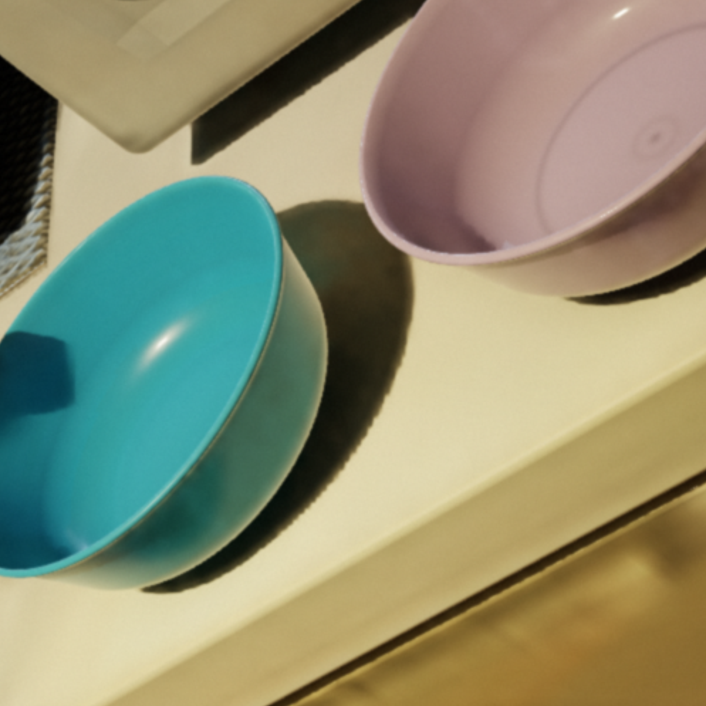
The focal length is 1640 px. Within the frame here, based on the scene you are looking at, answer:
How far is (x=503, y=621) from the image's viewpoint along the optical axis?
1.324ft

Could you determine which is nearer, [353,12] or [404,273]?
[404,273]

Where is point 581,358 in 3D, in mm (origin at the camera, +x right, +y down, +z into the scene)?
(51, 1, 363)

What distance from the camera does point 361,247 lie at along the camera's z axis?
0.442 m

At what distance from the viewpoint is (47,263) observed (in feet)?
1.840

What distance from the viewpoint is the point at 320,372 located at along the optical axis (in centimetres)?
39.8

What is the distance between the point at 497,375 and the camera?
37.8 cm

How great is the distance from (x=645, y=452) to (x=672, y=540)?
36mm

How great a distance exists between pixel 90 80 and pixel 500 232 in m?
0.152

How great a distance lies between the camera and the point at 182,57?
0.478 m

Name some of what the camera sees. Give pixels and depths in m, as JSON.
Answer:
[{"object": "blue bowl", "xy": [162, 459], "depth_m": 0.442}]

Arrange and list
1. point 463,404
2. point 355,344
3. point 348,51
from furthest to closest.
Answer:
1. point 348,51
2. point 355,344
3. point 463,404

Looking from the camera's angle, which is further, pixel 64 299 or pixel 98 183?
pixel 98 183

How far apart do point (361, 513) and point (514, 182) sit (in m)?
0.090

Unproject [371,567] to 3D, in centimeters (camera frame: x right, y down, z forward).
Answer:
(0.4, 5.0, 38.1)

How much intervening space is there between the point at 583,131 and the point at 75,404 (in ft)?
0.538

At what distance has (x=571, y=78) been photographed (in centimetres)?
41.0

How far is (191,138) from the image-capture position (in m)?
0.541
